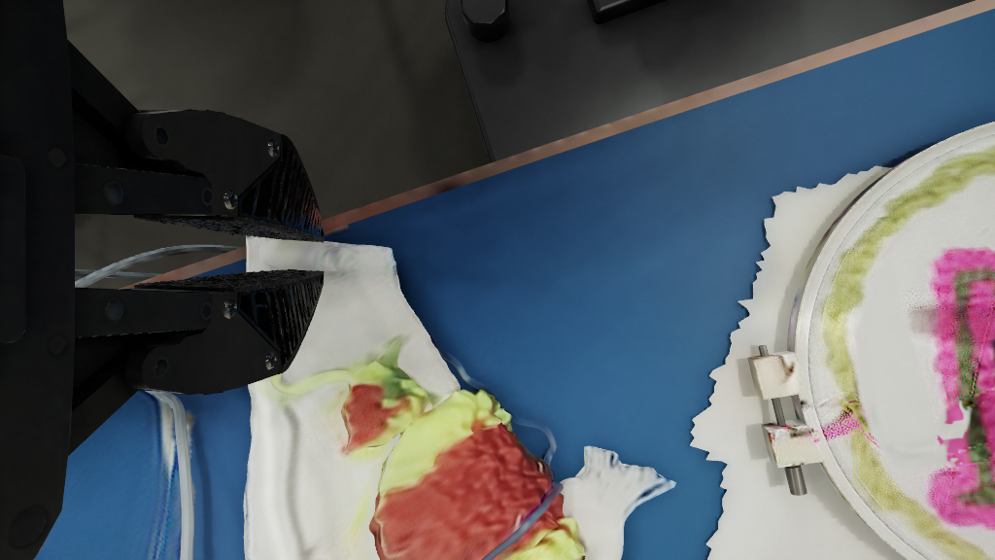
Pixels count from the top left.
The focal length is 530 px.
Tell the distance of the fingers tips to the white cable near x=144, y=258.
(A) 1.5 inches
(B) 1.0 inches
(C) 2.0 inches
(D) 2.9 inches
D
